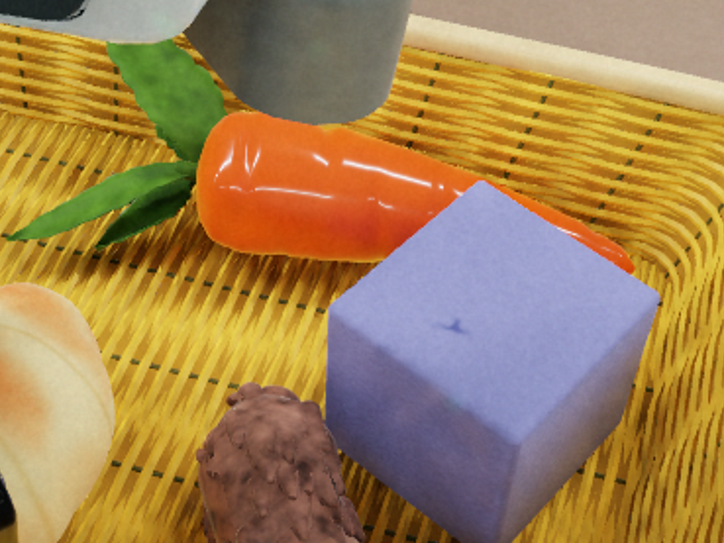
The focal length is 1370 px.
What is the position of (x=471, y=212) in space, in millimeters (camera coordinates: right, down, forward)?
(29, -16, 362)

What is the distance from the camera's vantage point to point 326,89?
0.667 ft

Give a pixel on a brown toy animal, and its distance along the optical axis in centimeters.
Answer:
[256, 449], 33.7 centimeters

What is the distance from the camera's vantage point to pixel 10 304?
0.35 meters

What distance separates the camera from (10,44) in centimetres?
45.4

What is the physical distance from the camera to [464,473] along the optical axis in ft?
1.12

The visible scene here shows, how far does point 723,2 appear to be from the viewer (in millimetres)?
531

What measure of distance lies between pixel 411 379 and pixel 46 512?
3.50 inches

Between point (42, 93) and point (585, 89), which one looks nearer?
point (585, 89)

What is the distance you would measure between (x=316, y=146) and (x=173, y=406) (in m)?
0.09

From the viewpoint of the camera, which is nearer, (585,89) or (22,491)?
(22,491)

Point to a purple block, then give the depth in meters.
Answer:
[556, 344], 0.335 meters

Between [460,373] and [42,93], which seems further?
[42,93]

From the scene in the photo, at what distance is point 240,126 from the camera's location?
0.40 m

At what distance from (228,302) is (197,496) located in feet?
0.22

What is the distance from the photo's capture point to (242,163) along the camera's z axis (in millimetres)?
399

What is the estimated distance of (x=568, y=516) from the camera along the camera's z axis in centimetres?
37.3

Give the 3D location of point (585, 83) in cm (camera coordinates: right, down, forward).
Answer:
(6.8, -5.7, 41.1)

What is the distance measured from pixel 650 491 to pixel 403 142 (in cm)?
14.1
